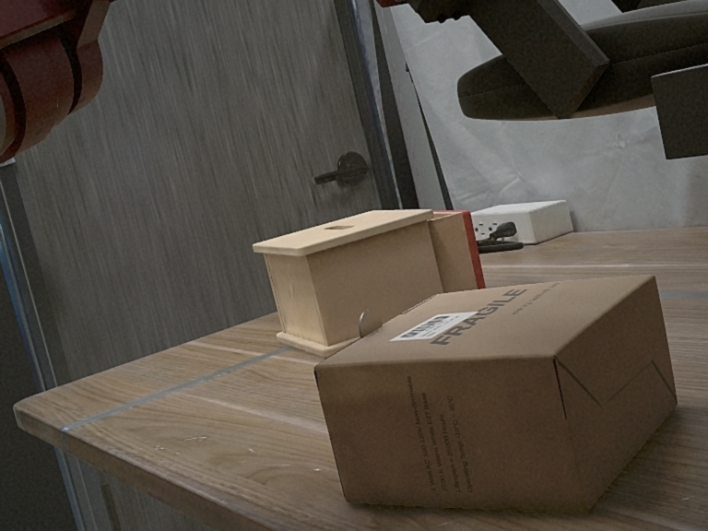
1. I want to know how far the thin round disc located at [374, 322] is from the camera.
1) 42.2cm
2) 63.3cm
2
2. Report the depth value at the cardboard packing box located at [541, 397].
1) 519.0cm
2) 238.5cm
3) 109.6cm
4) 50.4cm
4
3. Please determine whether point [459, 64] is closer to the camera than point [426, 328].
1) Yes
2) No
2
